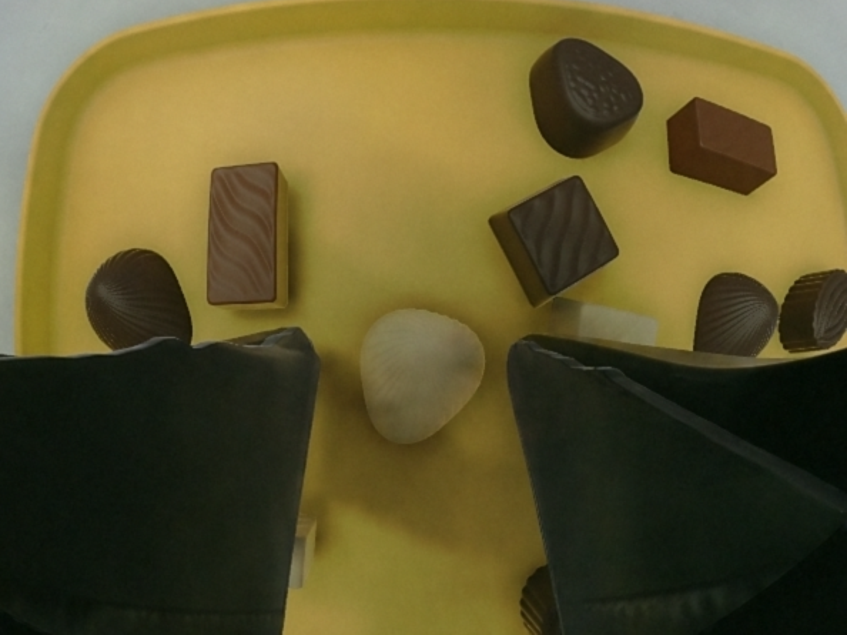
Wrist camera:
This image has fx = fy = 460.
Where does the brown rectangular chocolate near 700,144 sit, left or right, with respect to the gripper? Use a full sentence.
From the hand's current position, the brown rectangular chocolate near 700,144 is to the right.
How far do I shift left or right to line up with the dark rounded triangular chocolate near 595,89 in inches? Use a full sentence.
Measured sideways from the fingers, the position of the dark rounded triangular chocolate near 595,89 is 1.9 inches right.
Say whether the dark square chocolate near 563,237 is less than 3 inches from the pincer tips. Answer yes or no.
Yes.
